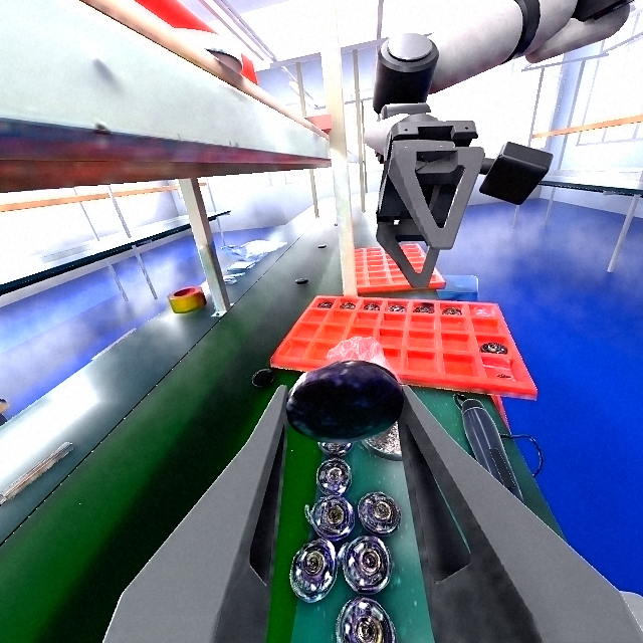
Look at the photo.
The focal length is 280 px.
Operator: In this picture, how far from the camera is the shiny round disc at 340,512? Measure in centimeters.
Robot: 35.4
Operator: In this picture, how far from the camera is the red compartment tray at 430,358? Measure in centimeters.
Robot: 60.8
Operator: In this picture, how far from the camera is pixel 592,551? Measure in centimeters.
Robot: 88.2
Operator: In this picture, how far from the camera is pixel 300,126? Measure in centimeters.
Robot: 43.8
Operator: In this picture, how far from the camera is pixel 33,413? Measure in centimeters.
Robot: 62.5
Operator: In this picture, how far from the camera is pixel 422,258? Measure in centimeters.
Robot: 118.3
